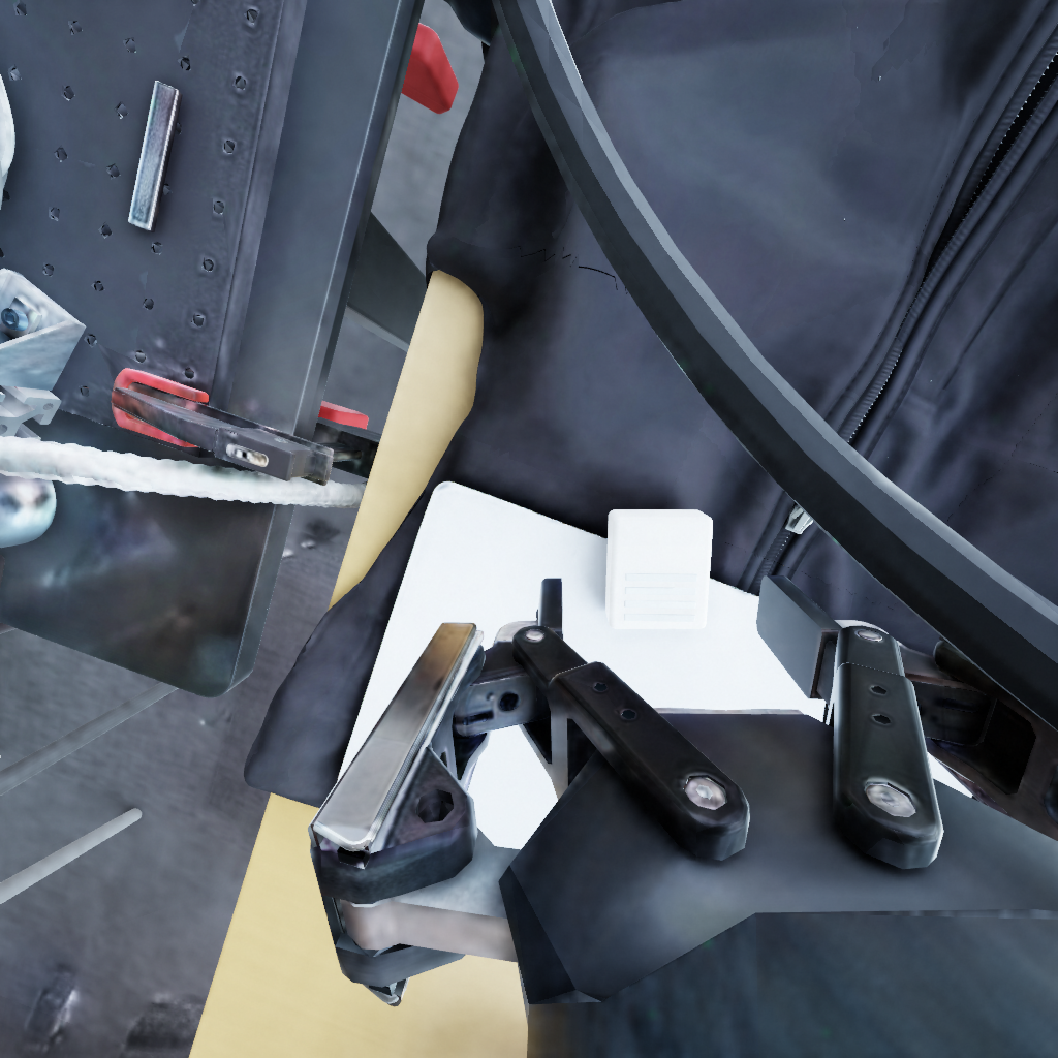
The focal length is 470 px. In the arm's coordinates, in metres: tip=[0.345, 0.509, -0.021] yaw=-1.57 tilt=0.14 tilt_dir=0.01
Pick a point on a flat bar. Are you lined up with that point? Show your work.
Flat bar: at (161, 104)
Where the gripper would land: (642, 570)
Gap right in the picture: about -0.204 m
Gap up in the picture: about 0.202 m
Picture right, in the arm's axes = (cos(yaw), sin(yaw)) = (cos(-1.57), sin(-1.57)) = (0.001, -1.000)
Picture up, in the arm's axes = (-sin(yaw), cos(yaw)) = (1.000, 0.001)
Move = gap right * picture right + gap up * picture up = -0.204 * (0.001, -1.000) + 0.202 * (1.000, 0.001) = (0.202, 0.204) m
New position = tip + move = (0.345, 0.509) + (0.202, 0.204) = (0.547, 0.713) m
Distance to move = sqrt(0.202^2 + 0.204^2) = 0.287 m
Lined up (within 0.02 m)? 0.287 >= 0.02, so no
